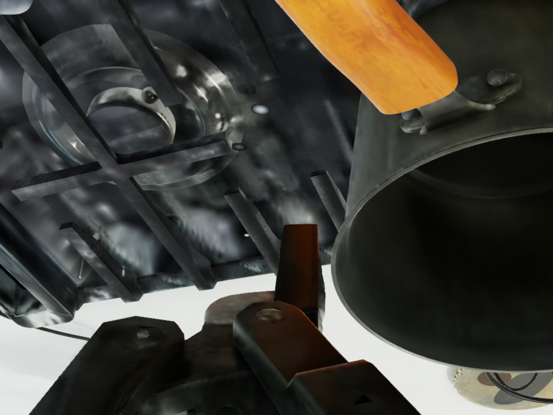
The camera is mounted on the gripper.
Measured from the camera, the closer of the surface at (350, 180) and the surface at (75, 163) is the surface at (350, 180).
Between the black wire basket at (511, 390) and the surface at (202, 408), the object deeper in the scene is the black wire basket at (511, 390).
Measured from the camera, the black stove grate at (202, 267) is 55.9 cm away.
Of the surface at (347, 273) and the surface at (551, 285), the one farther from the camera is the surface at (551, 285).
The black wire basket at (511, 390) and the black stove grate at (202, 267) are 22.7 cm apart.
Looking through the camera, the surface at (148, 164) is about 47.4 cm away.
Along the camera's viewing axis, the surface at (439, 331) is 40.6 cm out.
